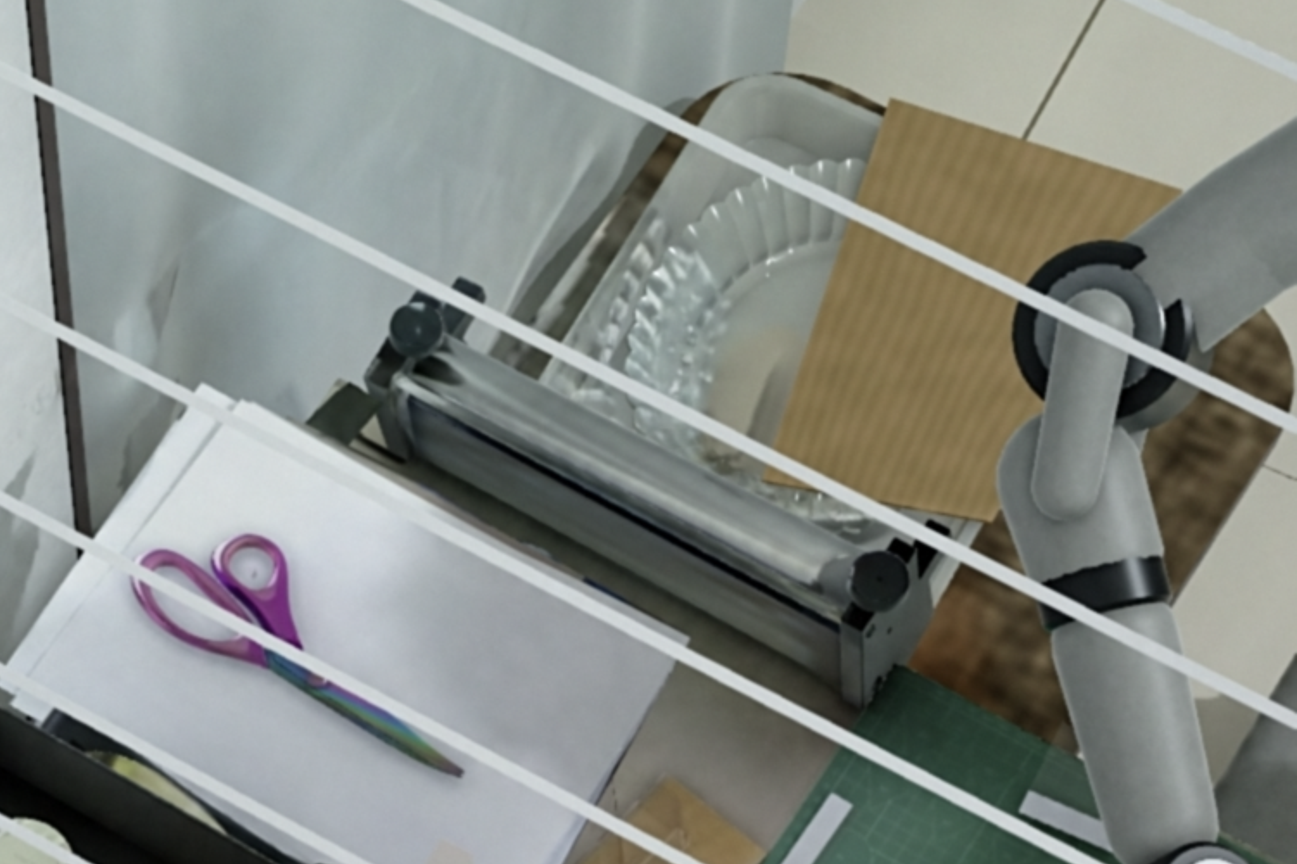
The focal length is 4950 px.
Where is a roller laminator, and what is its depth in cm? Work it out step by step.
Position in the image: (679, 501)
Edge pixels: (371, 363), (920, 639)
Size in the image = √((920 − 371)² + (639 − 363)²) = 614 px
True size ≈ 34.1 cm
Depth = focal length × true size ÷ size in the image = 4950 × 34.1 ÷ 614 = 274.9 cm
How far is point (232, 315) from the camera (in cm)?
297.2
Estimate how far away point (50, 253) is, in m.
2.606
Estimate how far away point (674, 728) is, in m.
2.746
